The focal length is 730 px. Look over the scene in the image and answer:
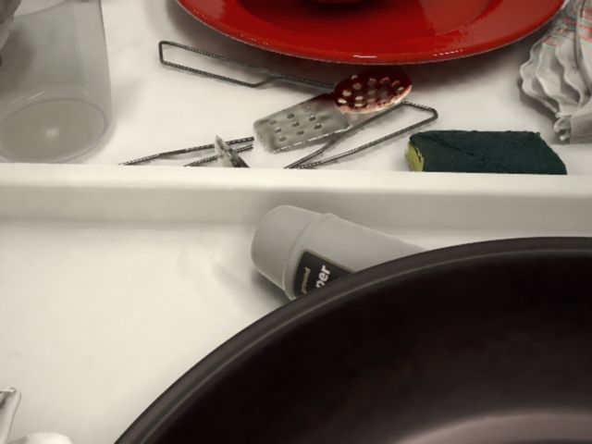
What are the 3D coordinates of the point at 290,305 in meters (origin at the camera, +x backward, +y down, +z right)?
(-0.218, 0.025, -0.002)

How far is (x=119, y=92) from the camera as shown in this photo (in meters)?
0.403

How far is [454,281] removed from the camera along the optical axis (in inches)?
9.18

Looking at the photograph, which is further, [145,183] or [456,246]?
[145,183]

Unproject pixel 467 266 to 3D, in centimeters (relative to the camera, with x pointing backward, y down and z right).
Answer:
(-23.2, 1.4, 5.5)

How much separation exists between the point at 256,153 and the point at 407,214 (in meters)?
0.093

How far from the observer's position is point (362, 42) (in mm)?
404

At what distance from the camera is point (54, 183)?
1.011ft

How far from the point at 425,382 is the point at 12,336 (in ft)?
0.513

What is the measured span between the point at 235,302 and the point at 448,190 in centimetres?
9.9

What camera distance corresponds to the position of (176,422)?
193 mm

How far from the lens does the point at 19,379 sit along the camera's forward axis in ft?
0.871

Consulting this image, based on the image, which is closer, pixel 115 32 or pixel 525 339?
pixel 525 339

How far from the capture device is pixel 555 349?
9.74 inches

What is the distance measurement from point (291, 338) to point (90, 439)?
0.283 ft

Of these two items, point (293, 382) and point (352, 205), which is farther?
point (352, 205)

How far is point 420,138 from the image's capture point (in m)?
0.349
